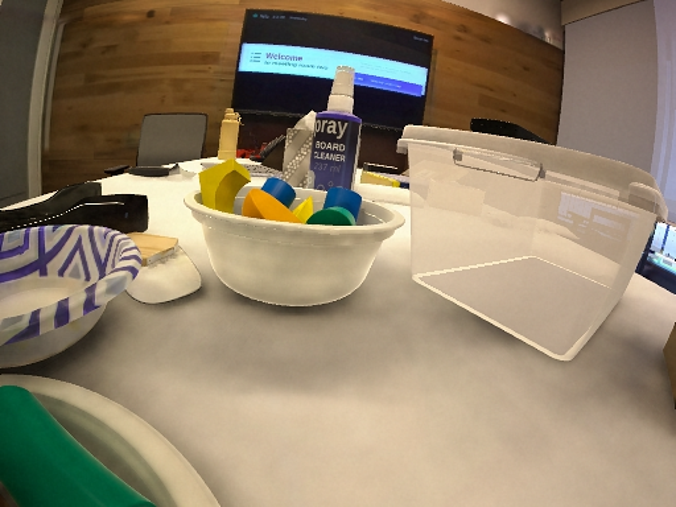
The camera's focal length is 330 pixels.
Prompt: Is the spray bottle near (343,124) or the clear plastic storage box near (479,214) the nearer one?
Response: clear plastic storage box

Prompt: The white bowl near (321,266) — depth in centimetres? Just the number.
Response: 18.1

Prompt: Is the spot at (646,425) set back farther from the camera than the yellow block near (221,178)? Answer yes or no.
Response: no

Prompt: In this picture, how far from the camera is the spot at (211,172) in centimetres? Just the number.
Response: 21.6

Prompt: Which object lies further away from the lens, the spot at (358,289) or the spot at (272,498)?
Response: spot at (358,289)

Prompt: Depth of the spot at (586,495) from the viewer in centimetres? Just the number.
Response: 7.6

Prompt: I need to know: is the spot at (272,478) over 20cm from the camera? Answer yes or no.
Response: no

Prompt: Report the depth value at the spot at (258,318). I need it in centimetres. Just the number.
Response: 18.5

